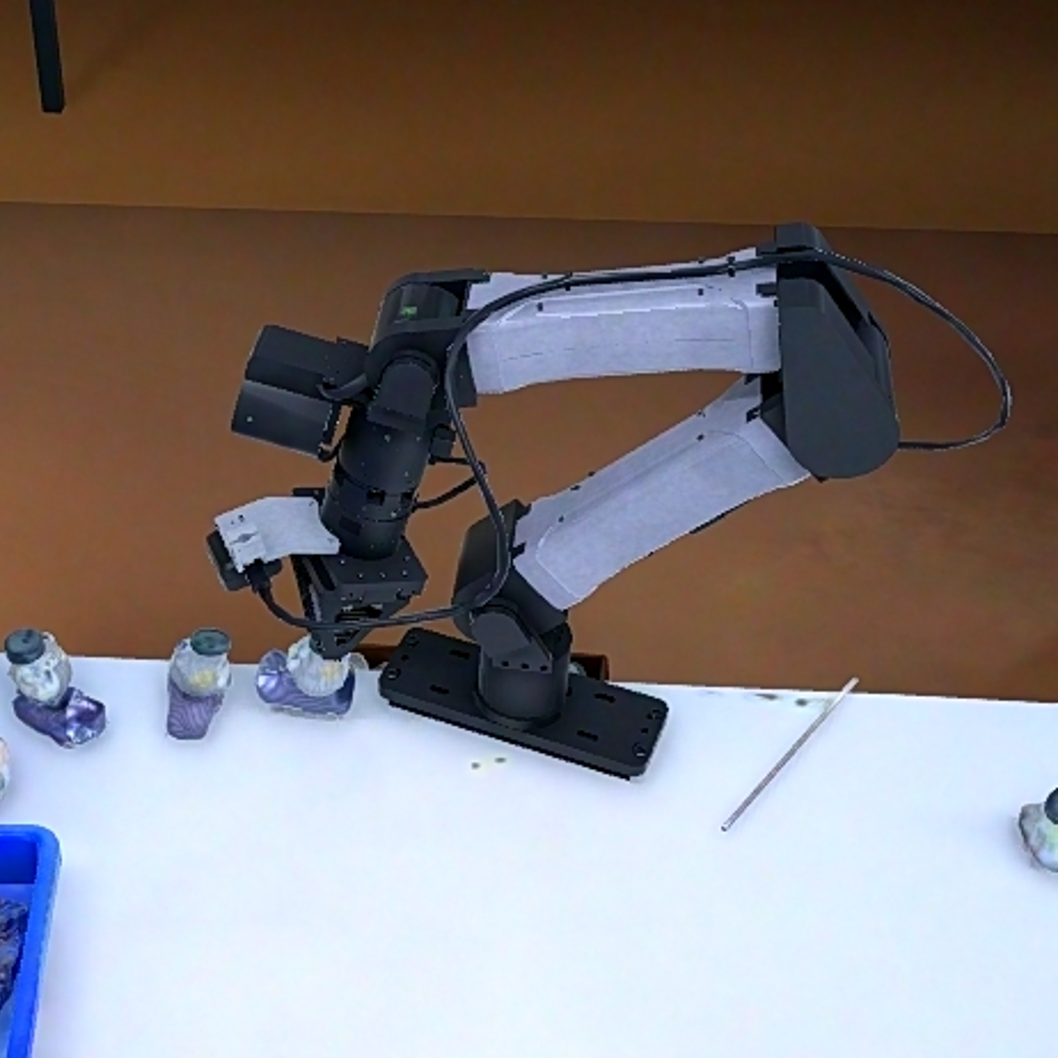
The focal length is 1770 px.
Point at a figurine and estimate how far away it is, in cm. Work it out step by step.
Position in the image: (308, 672)
Edge pixels: (260, 661), (356, 679)
Size in pixels = √((356 − 260)² + (679 − 661)²) = 98 px
Physical size ≈ 7.0 cm
Distance from the camera = focal length × physical size / size in pixels = 1770 × 7.0 / 98 = 126.4 cm
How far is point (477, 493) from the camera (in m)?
2.678
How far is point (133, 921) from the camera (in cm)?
113.4
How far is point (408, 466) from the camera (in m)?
1.115
